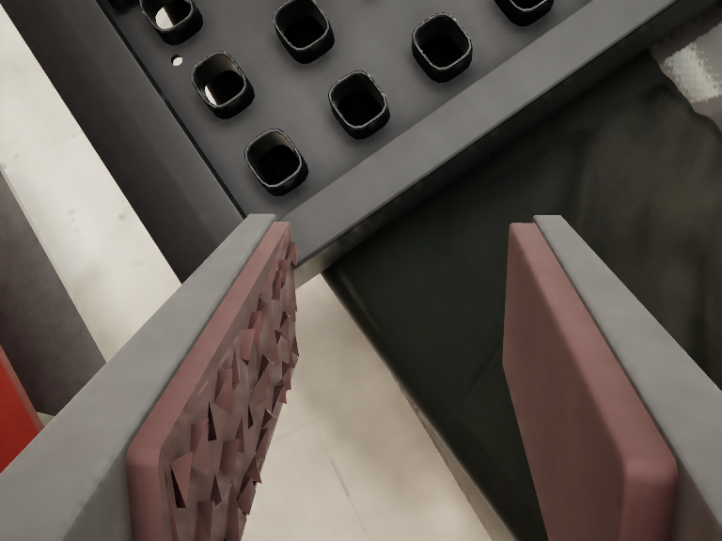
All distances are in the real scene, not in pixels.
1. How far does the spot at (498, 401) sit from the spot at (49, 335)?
Approx. 39.9 cm
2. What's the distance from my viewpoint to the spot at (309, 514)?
Approx. 57.7 cm
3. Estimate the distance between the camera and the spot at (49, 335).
Approx. 48.3 cm
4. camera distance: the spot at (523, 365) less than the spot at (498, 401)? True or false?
True
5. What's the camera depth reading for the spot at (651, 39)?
Approx. 15.6 cm
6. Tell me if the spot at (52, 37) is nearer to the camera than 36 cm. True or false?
True
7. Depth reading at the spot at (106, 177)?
Approx. 62.8 cm
